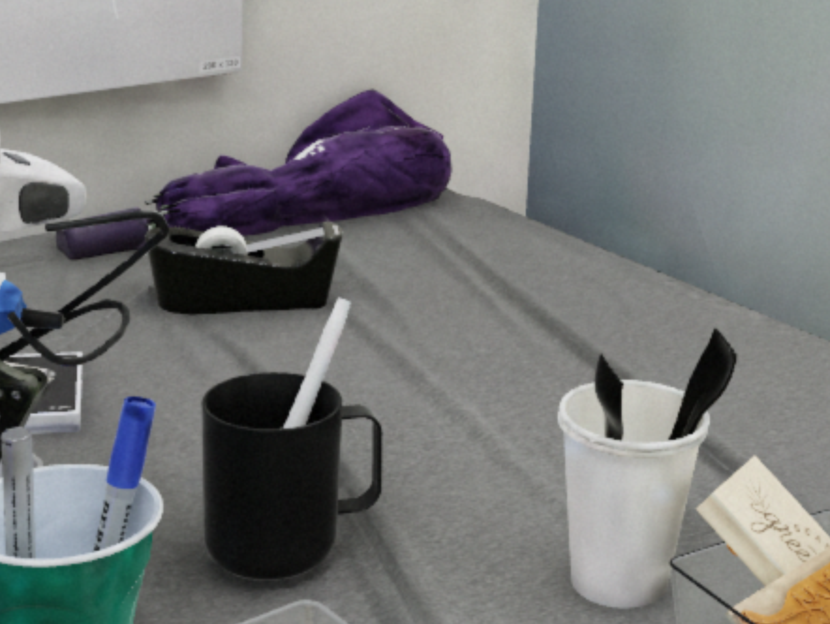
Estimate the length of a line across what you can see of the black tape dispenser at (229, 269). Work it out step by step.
Actual size ≈ 15.0 cm
Edges: (152, 272), (336, 265)
Size in pixels = √((336 − 152)² + (272 − 265)²) = 184 px
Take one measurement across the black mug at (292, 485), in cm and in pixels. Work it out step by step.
Actual size ≈ 12.3 cm
Edges: (292, 374), (292, 576)
Size in pixels = 576 − 374 = 202 px
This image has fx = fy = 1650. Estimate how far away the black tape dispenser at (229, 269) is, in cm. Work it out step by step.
Distance from the camera = focal length × actual size ÷ size in pixels = 1650 × 15.0 ÷ 184 = 134.5 cm
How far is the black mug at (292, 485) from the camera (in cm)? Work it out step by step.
Distance from the camera = focal length × actual size ÷ size in pixels = 1650 × 12.3 ÷ 202 = 100.5 cm
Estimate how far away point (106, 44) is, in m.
1.497
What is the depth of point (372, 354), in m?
1.316
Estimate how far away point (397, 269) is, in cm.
150.3
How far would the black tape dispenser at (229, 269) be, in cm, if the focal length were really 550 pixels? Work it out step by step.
Distance from the camera = focal length × actual size ÷ size in pixels = 550 × 15.0 ÷ 184 = 44.8 cm
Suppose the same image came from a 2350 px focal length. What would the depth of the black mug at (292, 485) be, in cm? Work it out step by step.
Distance from the camera = focal length × actual size ÷ size in pixels = 2350 × 12.3 ÷ 202 = 143.1 cm
